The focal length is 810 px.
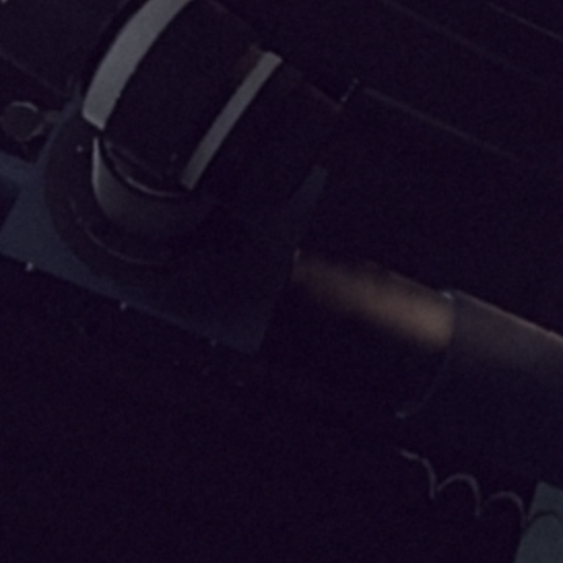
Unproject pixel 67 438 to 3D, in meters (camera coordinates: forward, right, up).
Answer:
(1.881, -0.480, -0.350)

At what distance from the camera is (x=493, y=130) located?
2.050 metres

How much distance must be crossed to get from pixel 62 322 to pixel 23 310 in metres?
0.092

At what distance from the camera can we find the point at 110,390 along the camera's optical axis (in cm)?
191.2

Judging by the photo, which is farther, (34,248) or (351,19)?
(351,19)

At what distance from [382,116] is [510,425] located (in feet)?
4.109

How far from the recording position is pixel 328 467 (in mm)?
1994

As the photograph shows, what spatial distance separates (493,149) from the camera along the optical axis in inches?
79.17

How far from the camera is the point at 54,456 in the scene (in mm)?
1874

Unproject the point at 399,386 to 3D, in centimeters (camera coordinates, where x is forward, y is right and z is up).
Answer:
(81.4, 11.9, -10.5)

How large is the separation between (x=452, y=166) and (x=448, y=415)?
1.308 meters

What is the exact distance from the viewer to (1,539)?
183.3 cm

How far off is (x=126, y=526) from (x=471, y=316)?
1314 millimetres

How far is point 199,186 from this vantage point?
434 millimetres

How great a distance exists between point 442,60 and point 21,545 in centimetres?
149.7

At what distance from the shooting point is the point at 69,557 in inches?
73.17

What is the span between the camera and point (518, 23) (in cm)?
204.9

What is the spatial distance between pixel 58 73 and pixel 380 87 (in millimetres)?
1680

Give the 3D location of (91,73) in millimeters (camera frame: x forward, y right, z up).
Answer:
(416, -97, 108)
